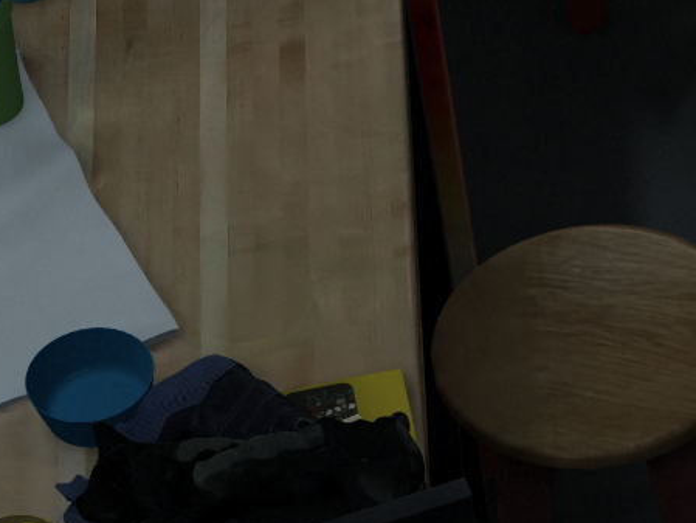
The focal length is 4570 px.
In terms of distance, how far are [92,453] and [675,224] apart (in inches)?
66.58

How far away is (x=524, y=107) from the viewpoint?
19.288 ft

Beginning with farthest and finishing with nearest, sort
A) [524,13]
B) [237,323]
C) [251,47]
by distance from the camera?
[524,13] → [251,47] → [237,323]

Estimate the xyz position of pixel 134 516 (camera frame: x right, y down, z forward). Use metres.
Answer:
(-0.188, 0.223, 4.011)

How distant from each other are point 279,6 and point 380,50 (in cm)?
12.9

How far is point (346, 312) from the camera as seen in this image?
4.23 m

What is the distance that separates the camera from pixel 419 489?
12.985 feet

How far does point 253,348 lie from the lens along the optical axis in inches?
165.97

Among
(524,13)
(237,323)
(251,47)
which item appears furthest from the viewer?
(524,13)

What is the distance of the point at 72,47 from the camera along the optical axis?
14.936 ft

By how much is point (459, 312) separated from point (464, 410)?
0.14 m

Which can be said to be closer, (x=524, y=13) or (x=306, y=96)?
(x=306, y=96)

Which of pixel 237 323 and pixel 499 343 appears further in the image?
pixel 499 343

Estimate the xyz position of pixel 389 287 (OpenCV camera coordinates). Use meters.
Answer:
(0.039, 0.025, 4.249)

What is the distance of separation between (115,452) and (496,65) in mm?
2002

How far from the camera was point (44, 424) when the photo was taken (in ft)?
13.71

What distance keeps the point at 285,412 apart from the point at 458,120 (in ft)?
5.98

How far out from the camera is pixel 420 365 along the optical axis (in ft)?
13.70

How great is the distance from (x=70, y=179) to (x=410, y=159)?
0.33 meters

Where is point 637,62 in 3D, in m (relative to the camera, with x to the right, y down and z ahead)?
(0.375, -0.257, 5.910)

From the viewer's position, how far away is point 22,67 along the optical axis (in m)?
4.52

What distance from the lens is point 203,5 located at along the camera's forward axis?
4.57 meters
